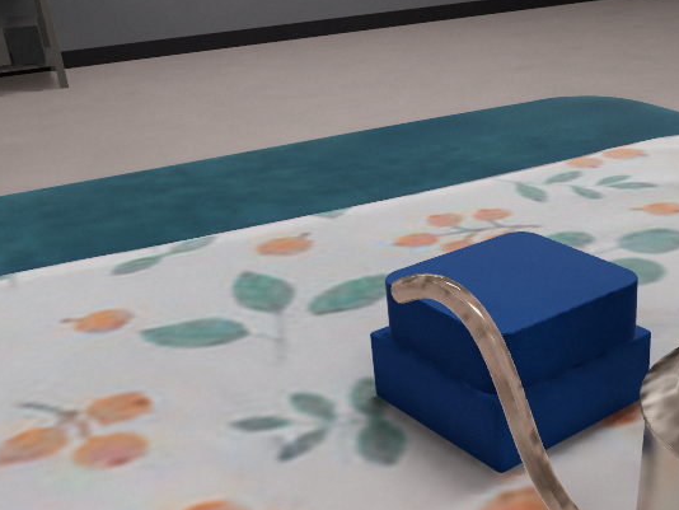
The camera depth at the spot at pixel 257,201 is 558 millimeters.
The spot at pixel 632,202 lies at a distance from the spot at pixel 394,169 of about 158 millimeters.
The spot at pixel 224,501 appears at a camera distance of 288 millimeters.
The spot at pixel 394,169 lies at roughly 592 millimeters from the camera.
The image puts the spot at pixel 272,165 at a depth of 622 millimeters.
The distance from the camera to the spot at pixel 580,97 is 721 millimeters.
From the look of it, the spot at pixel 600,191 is 513 millimeters from the camera.
